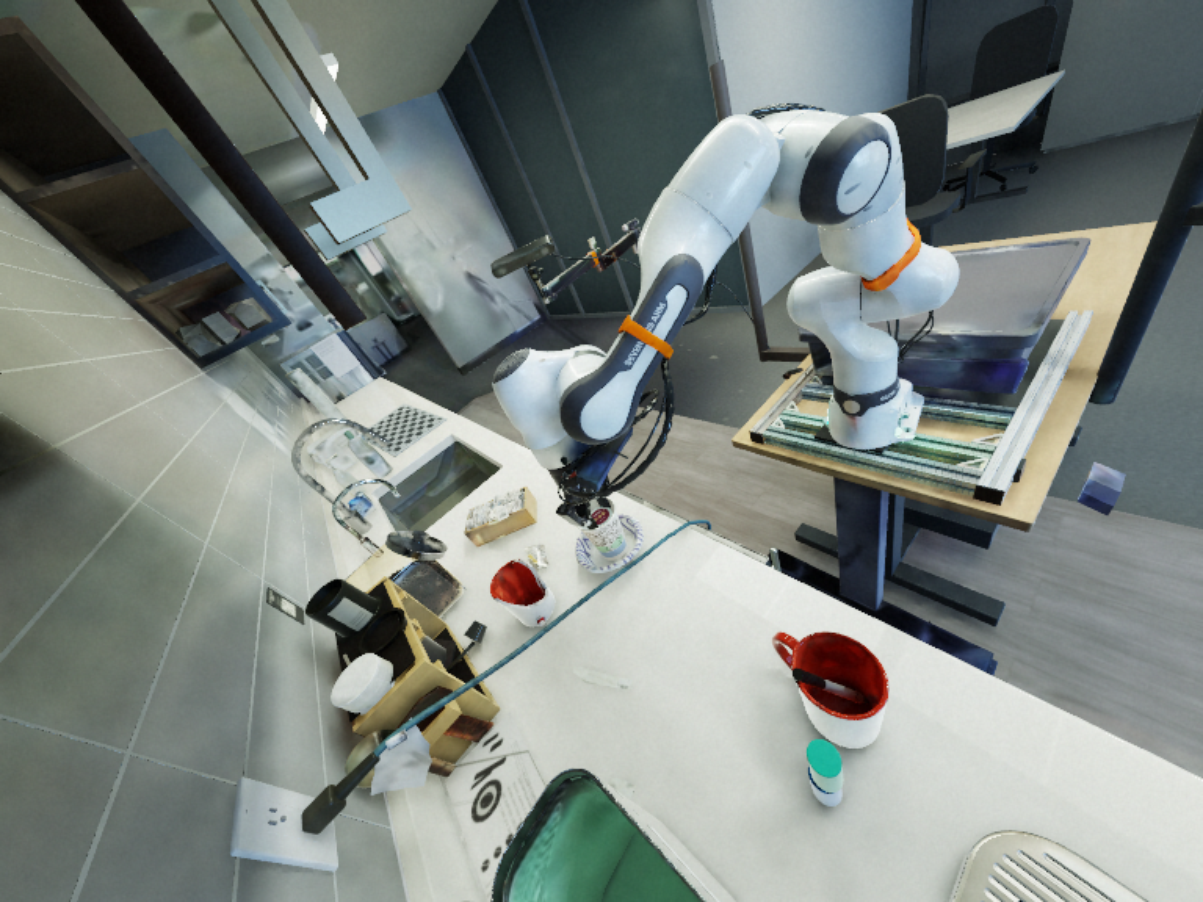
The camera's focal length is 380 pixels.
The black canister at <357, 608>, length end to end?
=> About 0.104 m.
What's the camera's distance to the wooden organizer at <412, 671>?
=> About 0.525 m.
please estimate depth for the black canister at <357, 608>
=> About 0.619 m.
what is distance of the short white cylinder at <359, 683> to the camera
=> About 0.502 m.
